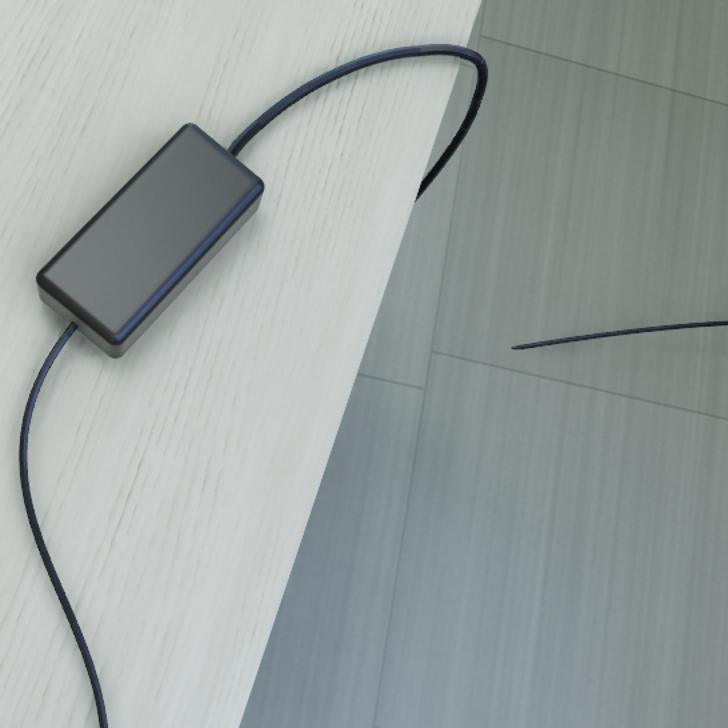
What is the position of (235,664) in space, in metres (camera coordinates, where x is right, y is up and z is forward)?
(-0.059, -0.137, 0.501)

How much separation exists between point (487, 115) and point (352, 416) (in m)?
0.452

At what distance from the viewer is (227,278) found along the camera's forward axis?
0.550 meters

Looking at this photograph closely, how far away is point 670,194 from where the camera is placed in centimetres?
150.0

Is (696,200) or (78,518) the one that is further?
(696,200)

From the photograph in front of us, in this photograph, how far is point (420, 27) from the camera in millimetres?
613

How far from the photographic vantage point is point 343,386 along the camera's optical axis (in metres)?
0.548

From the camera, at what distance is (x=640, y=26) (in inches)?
61.52

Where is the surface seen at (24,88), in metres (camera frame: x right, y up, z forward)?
(-0.168, 0.136, 0.554)

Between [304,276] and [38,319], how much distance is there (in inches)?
5.15

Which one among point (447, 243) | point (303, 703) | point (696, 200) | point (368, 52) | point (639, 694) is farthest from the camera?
point (696, 200)

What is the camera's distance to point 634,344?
142.7 centimetres

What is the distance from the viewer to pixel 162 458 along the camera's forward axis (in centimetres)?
51.9

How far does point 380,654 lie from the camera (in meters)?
1.251

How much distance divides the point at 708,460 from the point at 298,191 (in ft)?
3.222

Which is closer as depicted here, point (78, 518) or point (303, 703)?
point (78, 518)

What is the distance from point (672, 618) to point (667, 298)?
41.3 cm

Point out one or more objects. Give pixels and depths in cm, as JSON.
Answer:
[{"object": "power adapter", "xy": [146, 266], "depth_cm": 51.0}]
